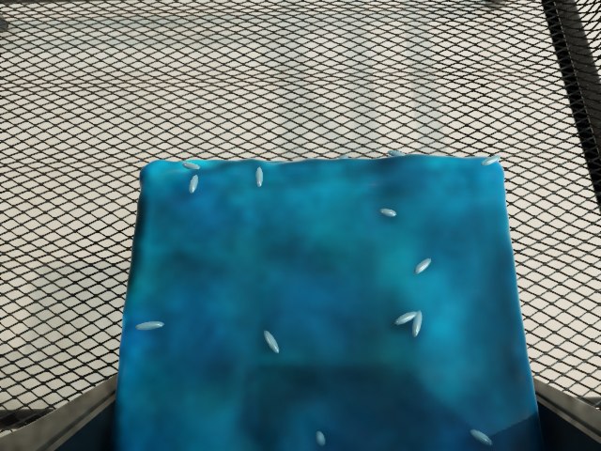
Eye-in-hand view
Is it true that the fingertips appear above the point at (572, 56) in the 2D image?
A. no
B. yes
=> A
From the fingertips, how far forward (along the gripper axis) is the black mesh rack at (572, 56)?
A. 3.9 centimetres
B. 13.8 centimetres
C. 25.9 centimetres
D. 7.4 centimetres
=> B
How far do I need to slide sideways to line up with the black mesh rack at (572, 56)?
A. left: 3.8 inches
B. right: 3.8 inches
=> B
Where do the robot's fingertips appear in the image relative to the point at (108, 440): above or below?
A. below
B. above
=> B
